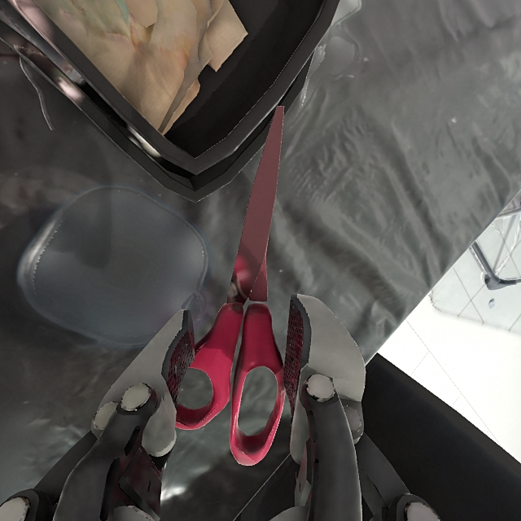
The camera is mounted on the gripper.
Prompt: How far ahead of the fingertips, along the approach axis, is the spot at (99, 40)? Reply in plain English.
Response: 4.5in forward.

Prompt: does the gripper need to shift right to line up with the spot at (375, 441)
Reply YES or NO.
Response: YES

Prompt: In this wrist-cam shot, is the spot at (99, 40) on the left or the right side of the fingers? Reply in plain English.
Response: I'm going with left.

Prompt: Is the spot at (375, 441) still farther away than 1.4in along the line the tool tip is pointing? Reply YES or NO.
Response: YES

Prompt: How far is the spot at (440, 448) from the end effector fingertips? Reply in plain English.
Response: About 14.5in from the spot at (440, 448).

